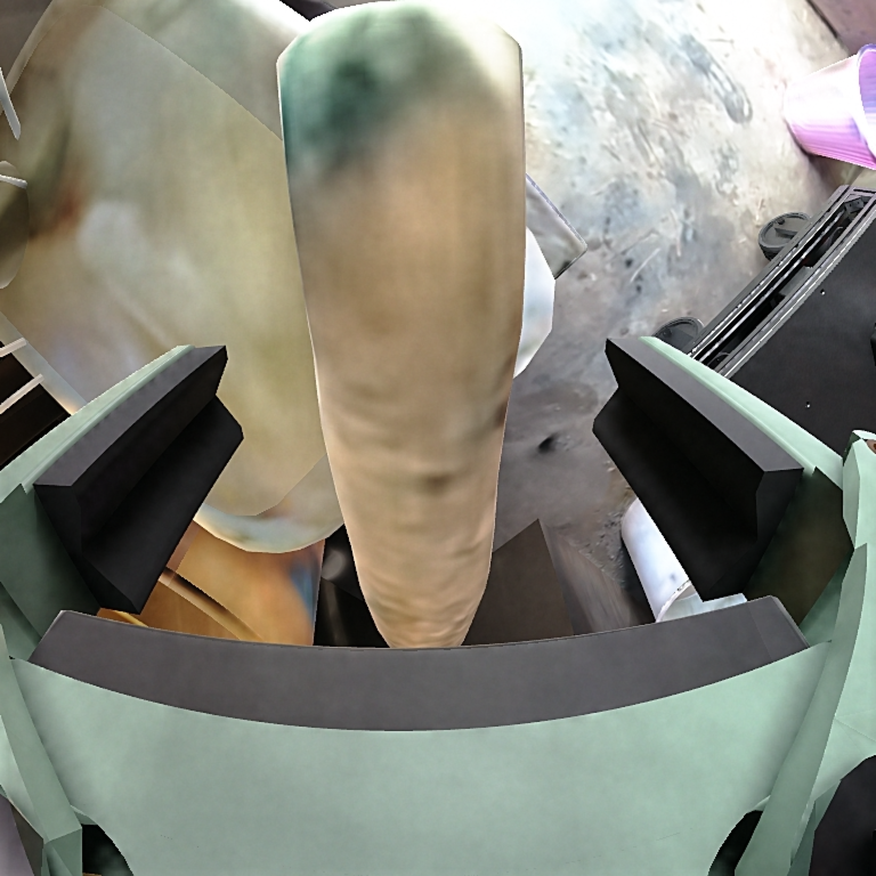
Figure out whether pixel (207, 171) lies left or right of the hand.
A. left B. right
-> A
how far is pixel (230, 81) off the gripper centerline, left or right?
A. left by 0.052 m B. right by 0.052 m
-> A
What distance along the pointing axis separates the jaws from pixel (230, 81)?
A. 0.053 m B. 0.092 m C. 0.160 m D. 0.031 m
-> D
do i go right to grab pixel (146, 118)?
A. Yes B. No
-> B
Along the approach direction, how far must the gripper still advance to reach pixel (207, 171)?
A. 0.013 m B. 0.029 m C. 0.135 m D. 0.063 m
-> B
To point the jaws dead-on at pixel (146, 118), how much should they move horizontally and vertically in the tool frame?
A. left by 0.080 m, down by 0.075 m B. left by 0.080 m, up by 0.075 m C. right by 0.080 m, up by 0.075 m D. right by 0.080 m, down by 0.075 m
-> B
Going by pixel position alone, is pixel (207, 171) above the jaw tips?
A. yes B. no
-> A
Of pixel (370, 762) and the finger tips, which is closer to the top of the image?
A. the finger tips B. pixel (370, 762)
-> A
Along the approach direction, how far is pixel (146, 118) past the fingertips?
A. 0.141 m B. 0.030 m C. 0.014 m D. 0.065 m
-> B
